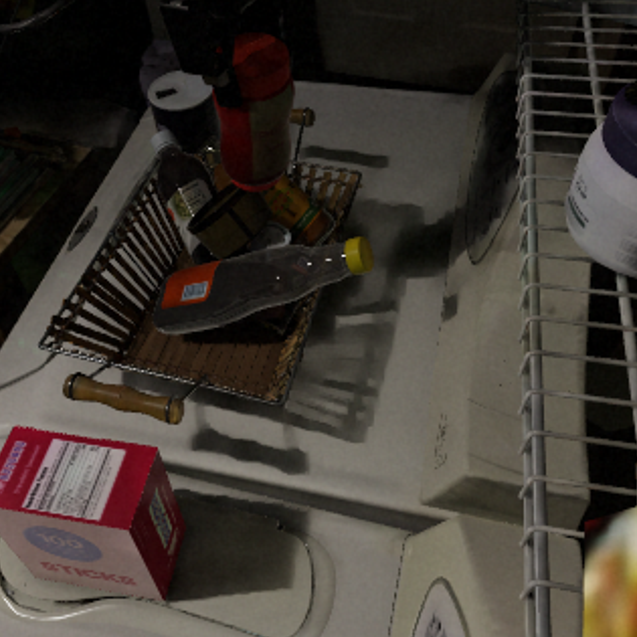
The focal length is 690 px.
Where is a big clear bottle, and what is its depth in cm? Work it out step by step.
Pixel: (225, 304)
Edges: (246, 255), (257, 319)
Size in the image = sqrt((257 - 246)^2 + (319 - 255)^2) = 65 px
Real size: about 7.0 cm
Distance from the camera = focal length * real size / size in the image = 690 * 7.0 / 65 = 74.3 cm
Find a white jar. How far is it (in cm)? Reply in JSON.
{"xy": [605, 215], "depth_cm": 39.0}
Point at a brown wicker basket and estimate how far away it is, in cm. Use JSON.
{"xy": [221, 358], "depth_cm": 75.9}
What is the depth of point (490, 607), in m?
0.47
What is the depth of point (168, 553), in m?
0.58
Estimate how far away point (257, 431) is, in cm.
70.8
